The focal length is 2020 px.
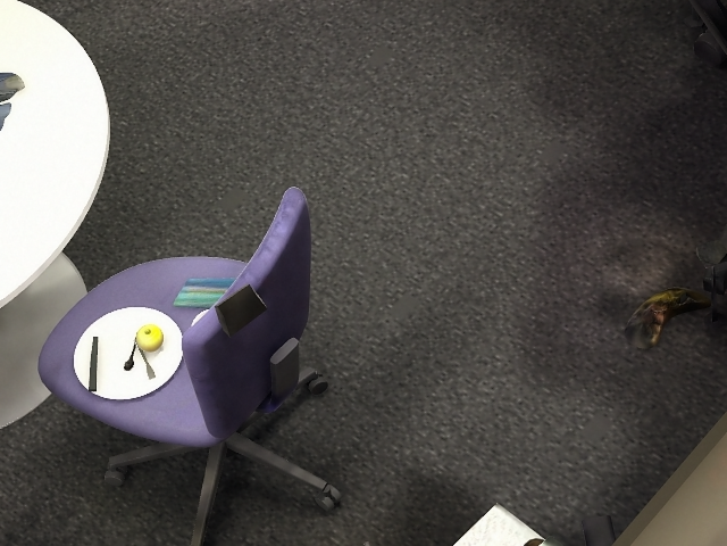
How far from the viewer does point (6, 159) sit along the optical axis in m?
4.911

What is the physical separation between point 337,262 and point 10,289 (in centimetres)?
111.7

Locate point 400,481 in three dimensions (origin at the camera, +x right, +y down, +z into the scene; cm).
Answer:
(9.2, 52.1, 505.9)

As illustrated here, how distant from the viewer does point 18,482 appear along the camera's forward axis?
5.229m

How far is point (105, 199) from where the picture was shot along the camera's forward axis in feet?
18.894

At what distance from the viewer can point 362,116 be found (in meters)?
5.792

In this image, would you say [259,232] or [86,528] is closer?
[86,528]

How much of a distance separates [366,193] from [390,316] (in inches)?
16.87

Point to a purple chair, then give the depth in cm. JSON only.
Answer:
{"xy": [245, 372], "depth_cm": 440.1}

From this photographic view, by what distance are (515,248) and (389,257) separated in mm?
342

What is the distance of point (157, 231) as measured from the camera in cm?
565.8

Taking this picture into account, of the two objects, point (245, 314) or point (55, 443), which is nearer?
point (245, 314)

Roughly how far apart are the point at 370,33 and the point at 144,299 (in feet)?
4.914

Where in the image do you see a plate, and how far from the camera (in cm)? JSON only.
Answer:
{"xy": [132, 385], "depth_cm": 466.7}

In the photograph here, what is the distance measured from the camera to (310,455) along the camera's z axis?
16.875ft

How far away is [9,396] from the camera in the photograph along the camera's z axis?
5.380 metres

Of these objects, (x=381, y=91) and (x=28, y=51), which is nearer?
(x=28, y=51)

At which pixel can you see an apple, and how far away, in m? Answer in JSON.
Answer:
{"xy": [151, 332], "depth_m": 4.676}

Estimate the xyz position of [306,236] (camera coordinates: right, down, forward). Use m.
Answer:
(-0.125, -0.081, 4.419)

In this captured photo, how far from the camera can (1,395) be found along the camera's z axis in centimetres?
538.5
